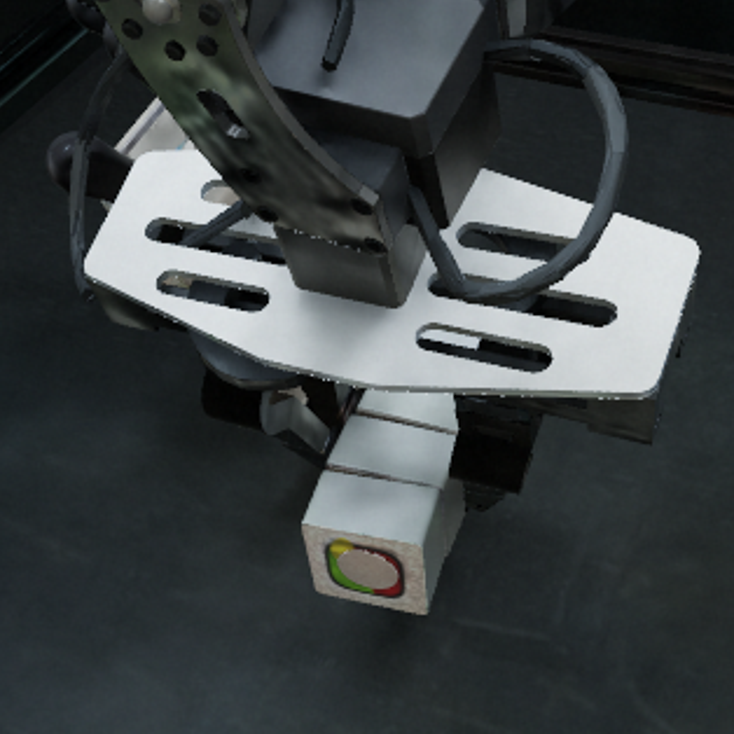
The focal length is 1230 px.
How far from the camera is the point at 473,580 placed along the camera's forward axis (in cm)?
44.0

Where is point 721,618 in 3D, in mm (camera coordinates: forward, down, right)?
(421, 84, 115)

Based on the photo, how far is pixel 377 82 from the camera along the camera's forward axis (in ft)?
0.757

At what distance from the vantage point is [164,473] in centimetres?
49.1

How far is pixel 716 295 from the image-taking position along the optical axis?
528 millimetres

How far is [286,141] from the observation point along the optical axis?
0.732 ft

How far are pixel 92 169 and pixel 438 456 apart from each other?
0.141m

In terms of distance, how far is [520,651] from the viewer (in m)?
0.419

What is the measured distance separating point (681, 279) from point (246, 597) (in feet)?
0.705

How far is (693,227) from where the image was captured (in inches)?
22.02

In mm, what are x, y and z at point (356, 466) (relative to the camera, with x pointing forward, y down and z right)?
(375, 30, -4)

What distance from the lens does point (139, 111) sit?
0.681 m

